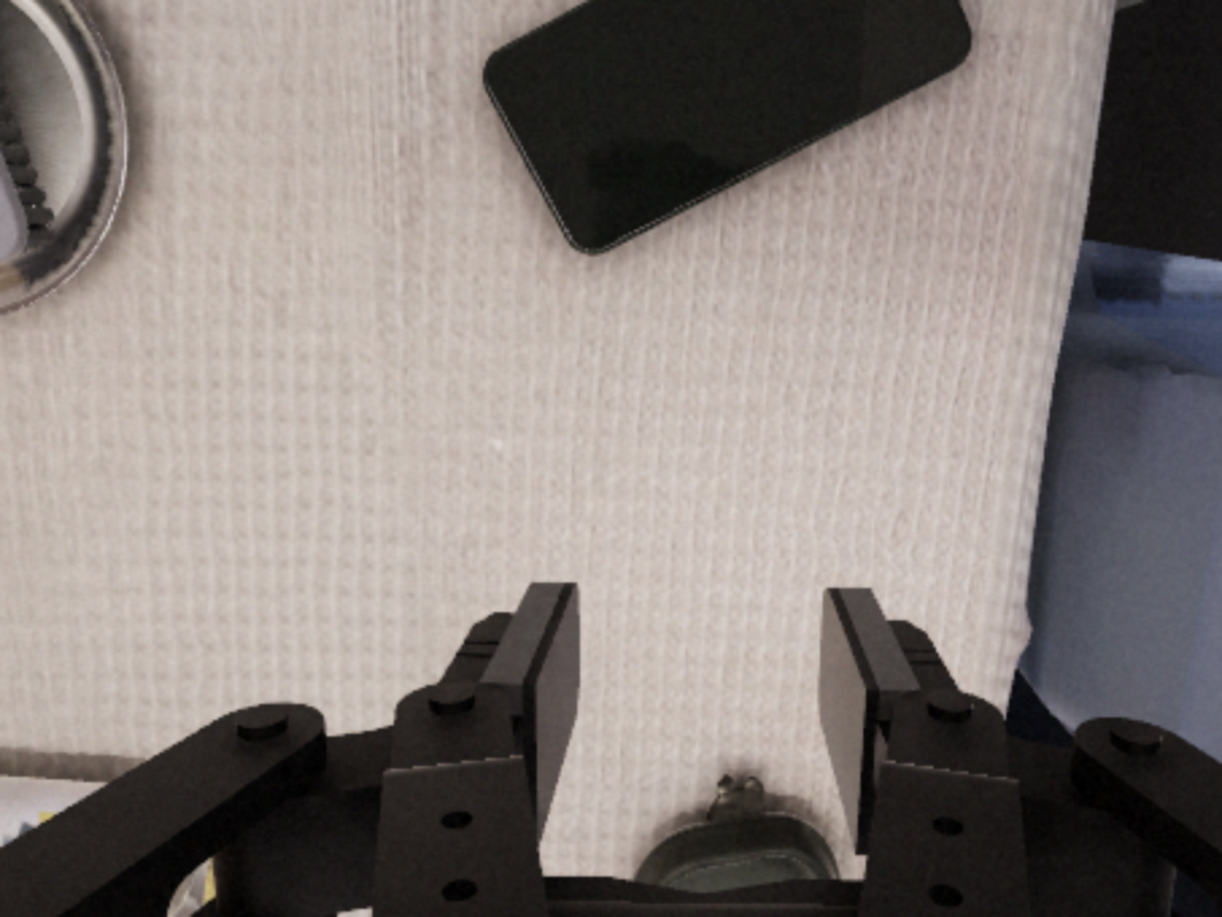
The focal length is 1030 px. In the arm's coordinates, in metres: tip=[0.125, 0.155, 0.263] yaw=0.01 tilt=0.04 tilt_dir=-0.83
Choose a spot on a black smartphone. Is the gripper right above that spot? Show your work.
Black smartphone: at (799, 60)
Spot straight below the gripper: (683, 367)
Offset right in the image ≈ 0.037 m
Offset up in the image ≈ 0.109 m
Image right, in the arm's axes = (cos(yaw), sin(yaw)) = (cos(0.01), sin(0.01)) = (1.000, 0.010)
Image up, in the arm's axes = (-sin(yaw), cos(yaw)) = (-0.010, 1.000)
Move = offset right * image right + offset up * image up = 0.037 * (1.000, 0.010) + 0.109 * (-0.010, 1.000) = (0.036, 0.109) m
Target = tip + move = (0.125, 0.155) + (0.036, 0.109) = (0.161, 0.264) m
Distance to move = sqrt(0.036^2 + 0.109^2) = 0.115 m
Lined up (within 0.02 m)? 0.115 >= 0.02, so no
